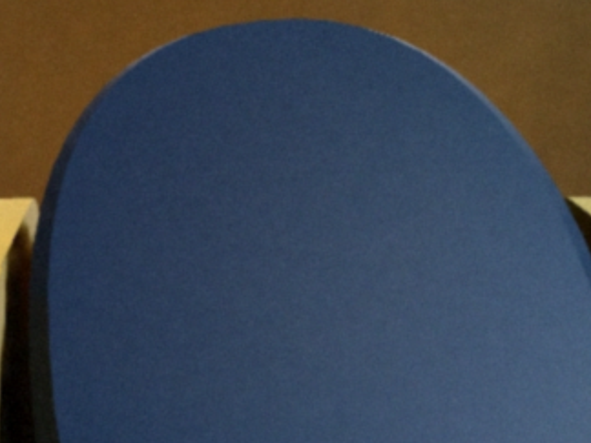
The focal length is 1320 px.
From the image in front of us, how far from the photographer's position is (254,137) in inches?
3.08

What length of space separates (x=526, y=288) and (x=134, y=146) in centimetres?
2.4

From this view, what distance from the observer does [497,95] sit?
0.233m

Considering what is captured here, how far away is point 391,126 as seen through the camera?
0.259 ft

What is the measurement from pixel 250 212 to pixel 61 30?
12.7 cm

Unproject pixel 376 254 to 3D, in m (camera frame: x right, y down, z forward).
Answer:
(0.004, 0.002, 0.073)

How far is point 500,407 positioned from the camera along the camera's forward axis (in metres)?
0.068

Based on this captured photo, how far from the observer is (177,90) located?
0.080 meters

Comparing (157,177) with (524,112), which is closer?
(157,177)

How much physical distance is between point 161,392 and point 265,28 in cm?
2.7

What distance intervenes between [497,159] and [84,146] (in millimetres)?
24

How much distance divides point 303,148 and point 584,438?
0.023 metres

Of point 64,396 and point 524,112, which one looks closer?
point 64,396

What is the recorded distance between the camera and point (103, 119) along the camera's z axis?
0.258 feet

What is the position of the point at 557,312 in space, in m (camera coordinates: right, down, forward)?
(0.014, 0.005, 0.071)

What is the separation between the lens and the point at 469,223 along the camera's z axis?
0.075 meters

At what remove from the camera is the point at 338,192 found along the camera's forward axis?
0.249 ft

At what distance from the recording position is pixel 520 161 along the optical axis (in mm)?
78

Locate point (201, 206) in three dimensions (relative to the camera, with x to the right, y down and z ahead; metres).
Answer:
(-0.005, -0.001, 0.075)

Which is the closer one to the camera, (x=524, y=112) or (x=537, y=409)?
(x=537, y=409)
